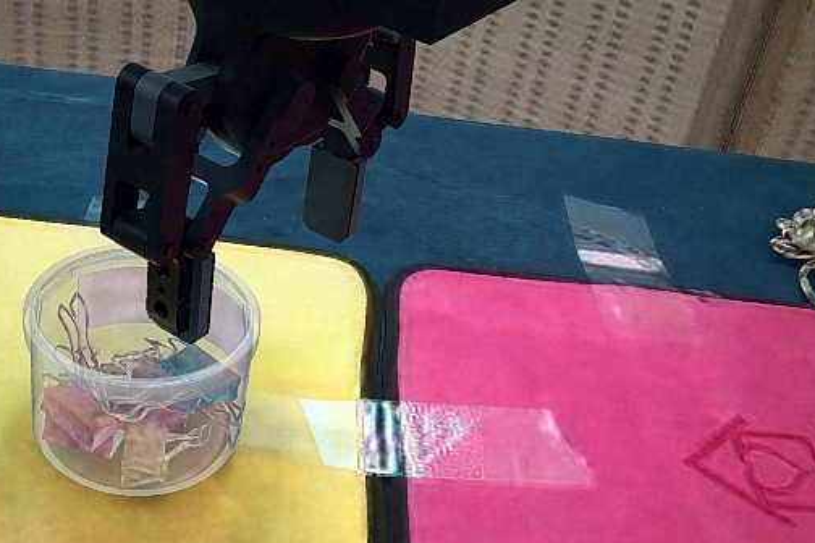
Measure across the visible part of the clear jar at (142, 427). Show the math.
Physical size ≈ 8.9 cm
Endpoints: (32, 424), (240, 431)
Apparent size = sqrt((240 - 32)^2 + (431 - 424)^2) = 208 px
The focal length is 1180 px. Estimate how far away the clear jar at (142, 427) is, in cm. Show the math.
Depth = focal length * physical size / apparent size = 1180 * 8.9 / 208 = 50.5 cm
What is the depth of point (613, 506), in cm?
53.5
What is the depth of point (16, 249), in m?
0.63
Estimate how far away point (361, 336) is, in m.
0.61
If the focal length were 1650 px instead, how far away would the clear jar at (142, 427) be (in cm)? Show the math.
Depth = focal length * physical size / apparent size = 1650 * 8.9 / 208 = 70.6 cm
